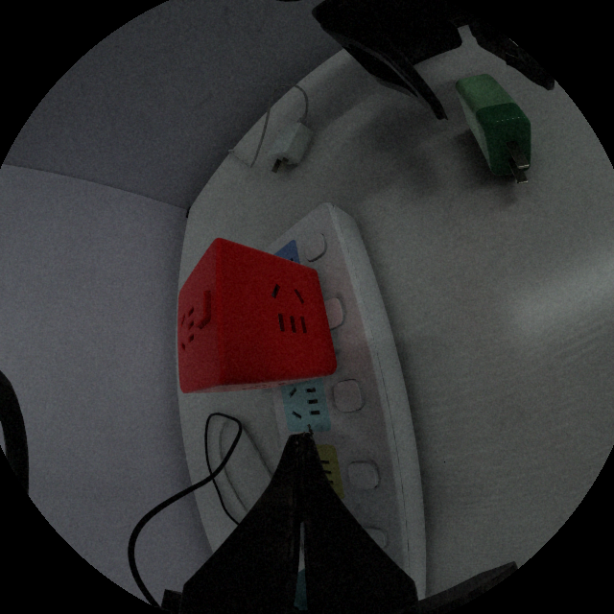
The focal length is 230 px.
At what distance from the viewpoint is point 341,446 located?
0.101m

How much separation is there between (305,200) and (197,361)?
6.40 inches

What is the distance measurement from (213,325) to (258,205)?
0.696 ft

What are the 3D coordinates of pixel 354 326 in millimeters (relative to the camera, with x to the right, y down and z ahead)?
(22, 9, 107)

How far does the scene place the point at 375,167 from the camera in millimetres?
143

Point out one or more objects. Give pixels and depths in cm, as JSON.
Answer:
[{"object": "black usb cable", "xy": [224, 463], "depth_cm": 14.2}, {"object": "red cube plug adapter", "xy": [237, 288], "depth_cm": 8.4}, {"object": "green plug", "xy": [498, 128], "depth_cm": 5.3}, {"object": "white plug", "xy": [294, 144], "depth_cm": 19.0}]

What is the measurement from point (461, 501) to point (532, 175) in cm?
17.9

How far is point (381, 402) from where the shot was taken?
92mm

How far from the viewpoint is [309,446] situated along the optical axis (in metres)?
0.076

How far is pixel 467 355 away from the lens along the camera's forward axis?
0.092 metres

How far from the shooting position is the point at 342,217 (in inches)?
5.26

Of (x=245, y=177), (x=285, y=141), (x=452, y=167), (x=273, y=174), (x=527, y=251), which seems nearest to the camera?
(x=527, y=251)

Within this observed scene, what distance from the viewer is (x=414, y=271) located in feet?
0.385

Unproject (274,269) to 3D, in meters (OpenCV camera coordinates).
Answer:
(-0.014, -0.017, 0.103)

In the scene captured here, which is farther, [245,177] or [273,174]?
[245,177]

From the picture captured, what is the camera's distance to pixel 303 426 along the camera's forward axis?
0.119 m

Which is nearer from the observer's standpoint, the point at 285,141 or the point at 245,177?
the point at 285,141

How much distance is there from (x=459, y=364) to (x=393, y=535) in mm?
94
